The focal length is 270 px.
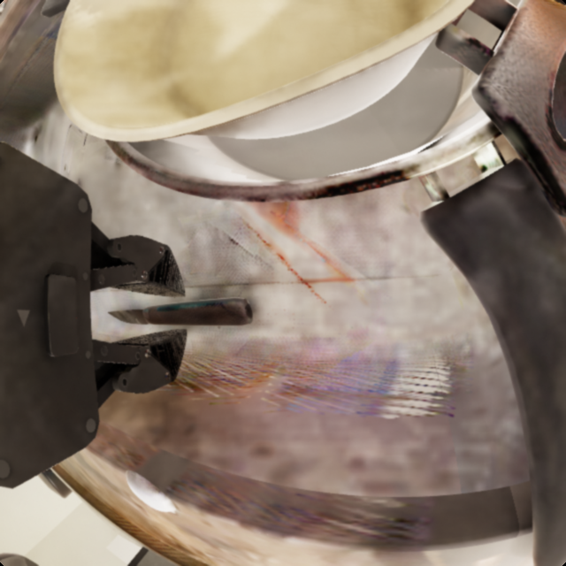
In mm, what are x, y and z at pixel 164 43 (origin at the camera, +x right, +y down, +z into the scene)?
(-69, -140, 106)

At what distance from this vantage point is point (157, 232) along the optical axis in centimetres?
20.9

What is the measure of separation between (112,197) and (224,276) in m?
0.143

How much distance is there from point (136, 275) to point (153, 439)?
8.4cm

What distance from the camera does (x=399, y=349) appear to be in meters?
0.161

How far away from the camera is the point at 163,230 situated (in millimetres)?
206

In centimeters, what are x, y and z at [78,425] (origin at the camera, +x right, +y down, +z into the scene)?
(-5.8, 4.1, 5.5)

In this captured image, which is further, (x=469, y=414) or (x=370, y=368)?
(x=370, y=368)

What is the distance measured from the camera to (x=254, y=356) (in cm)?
18.9

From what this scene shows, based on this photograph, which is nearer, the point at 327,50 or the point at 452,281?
the point at 327,50

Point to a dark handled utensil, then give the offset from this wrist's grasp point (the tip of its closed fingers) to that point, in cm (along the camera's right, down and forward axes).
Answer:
[213, 316], offset (2.7, 0.1, -0.4)

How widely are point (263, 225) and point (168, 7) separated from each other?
0.530 feet

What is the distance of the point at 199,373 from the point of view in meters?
0.177

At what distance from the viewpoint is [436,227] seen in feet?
0.199

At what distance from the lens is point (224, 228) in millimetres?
188

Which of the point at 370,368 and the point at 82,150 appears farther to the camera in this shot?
the point at 82,150

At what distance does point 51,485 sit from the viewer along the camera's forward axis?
447mm

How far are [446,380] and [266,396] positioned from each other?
10.3cm
